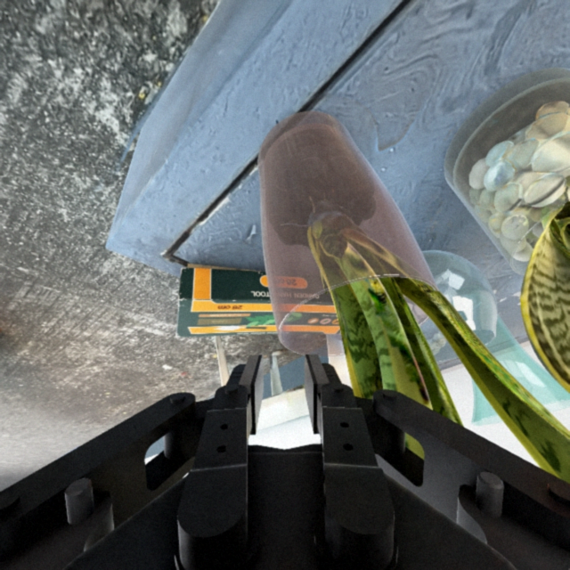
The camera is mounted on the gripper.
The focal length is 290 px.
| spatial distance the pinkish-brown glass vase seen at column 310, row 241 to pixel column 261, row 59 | 6.5 inches |
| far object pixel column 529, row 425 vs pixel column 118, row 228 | Pixel column 118, row 228 |
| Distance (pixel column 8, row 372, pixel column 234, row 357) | 36.6 inches |
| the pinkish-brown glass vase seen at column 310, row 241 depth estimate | 6.6 inches |
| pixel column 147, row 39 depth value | 17.0 inches |
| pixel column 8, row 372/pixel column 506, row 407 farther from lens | Pixel column 8, row 372 |
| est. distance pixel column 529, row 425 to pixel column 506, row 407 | 0.5 inches |
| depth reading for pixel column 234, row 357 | 55.1 inches |
